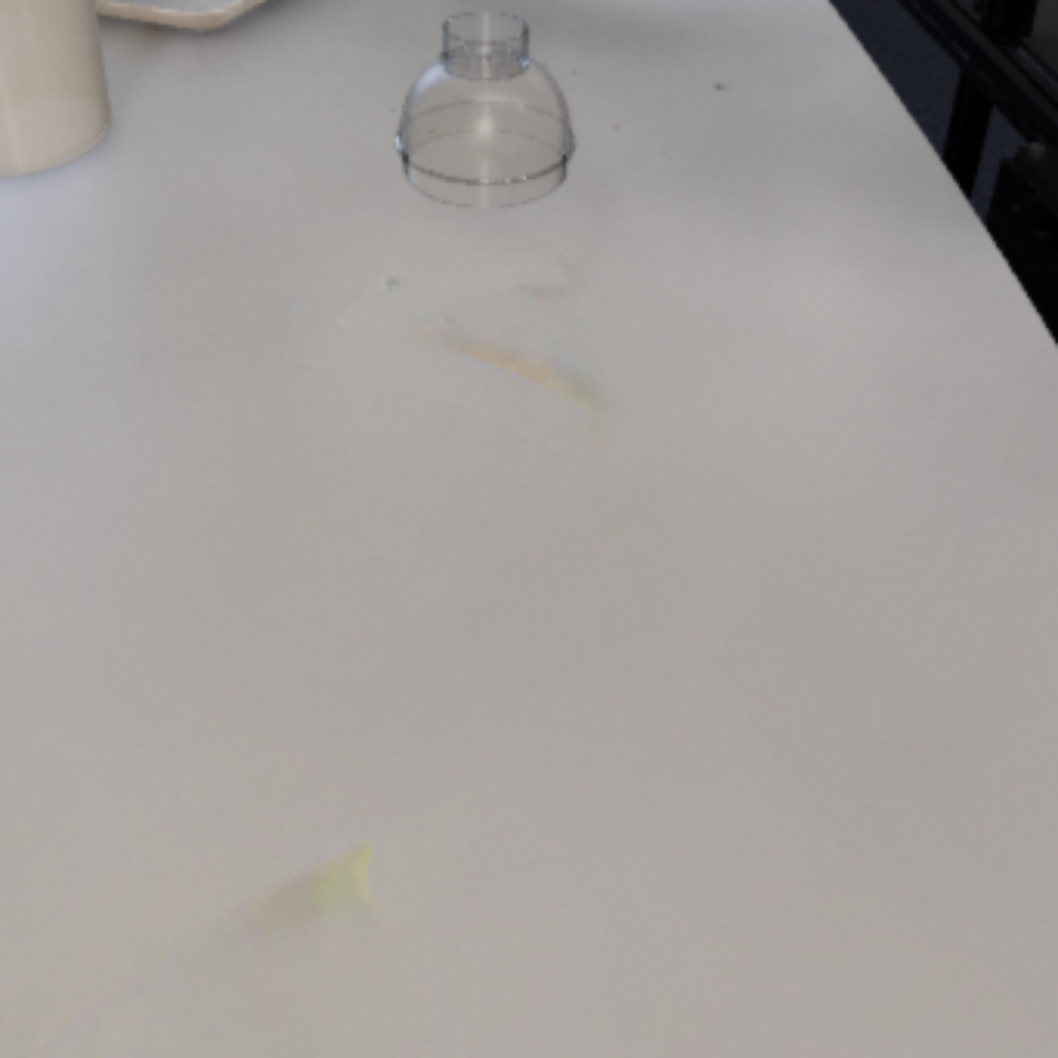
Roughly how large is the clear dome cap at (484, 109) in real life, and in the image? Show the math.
True size ≈ 7.8 cm
Endpoints: (402, 109), (568, 109)
Size in the image = 568 - 402 = 166 px
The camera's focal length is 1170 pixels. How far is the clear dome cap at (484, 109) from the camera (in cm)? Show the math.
Depth = focal length * true size / size in the image = 1170 * 7.8 / 166 = 55.0 cm
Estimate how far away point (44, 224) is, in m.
0.545
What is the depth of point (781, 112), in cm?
61.5
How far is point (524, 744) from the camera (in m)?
0.318
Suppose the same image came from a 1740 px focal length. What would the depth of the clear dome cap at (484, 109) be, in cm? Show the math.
Depth = focal length * true size / size in the image = 1740 * 7.8 / 166 = 81.8 cm
